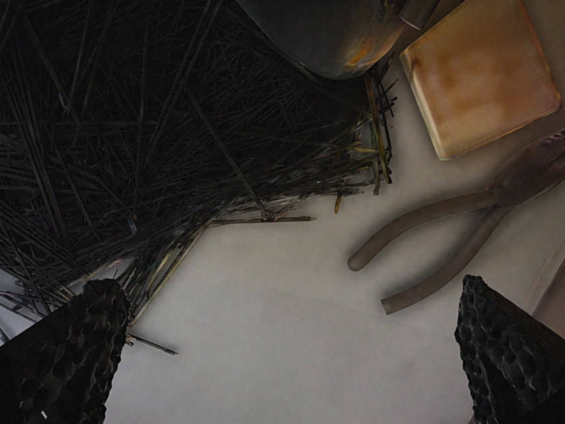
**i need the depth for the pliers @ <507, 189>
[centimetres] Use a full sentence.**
The pliers @ <507, 189> have a depth from the camera of 22.1 cm.

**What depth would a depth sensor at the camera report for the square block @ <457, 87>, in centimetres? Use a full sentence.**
From the look of it, the square block @ <457, 87> is 21.1 cm from the camera.

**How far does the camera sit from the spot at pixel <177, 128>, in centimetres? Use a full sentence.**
From where the picture was taken, the spot at pixel <177, 128> is about 22.5 cm away.

